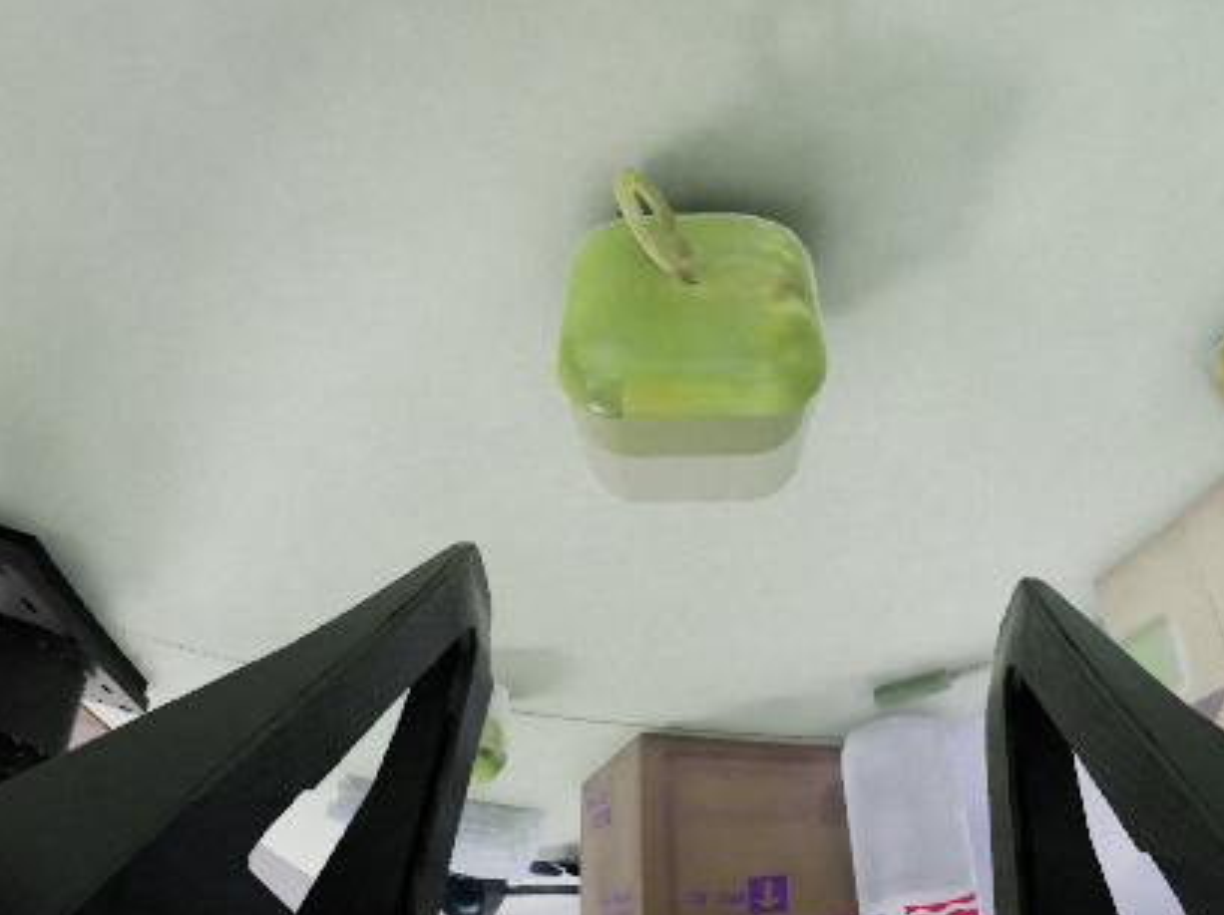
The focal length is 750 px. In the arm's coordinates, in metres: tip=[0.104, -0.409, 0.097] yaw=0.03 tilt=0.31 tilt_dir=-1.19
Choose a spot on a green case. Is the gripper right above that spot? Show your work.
Green case: pixel (734, 351)
Spot straight below the gripper: (729, 424)
Offset right in the picture ~ 0.001 m
Offset up in the picture ~ 0.012 m
Picture right, in the arm's axes = (cos(yaw), sin(yaw)) = (cos(0.03), sin(0.03)) = (1.000, 0.030)
Picture up, in the arm's axes = (-sin(yaw), cos(yaw)) = (-0.030, 1.000)
Move = offset right * picture right + offset up * picture up = 0.001 * (1.000, 0.030) + 0.012 * (-0.030, 1.000) = (0.001, 0.012) m
Target = tip + move = (0.104, -0.409) + (0.001, 0.012) = (0.105, -0.397) m
Length of the move = sqrt(0.001**2 + 0.012**2) = 0.012 m
Lined up (within 0.02 m)? 0.012 < 0.02, so yes
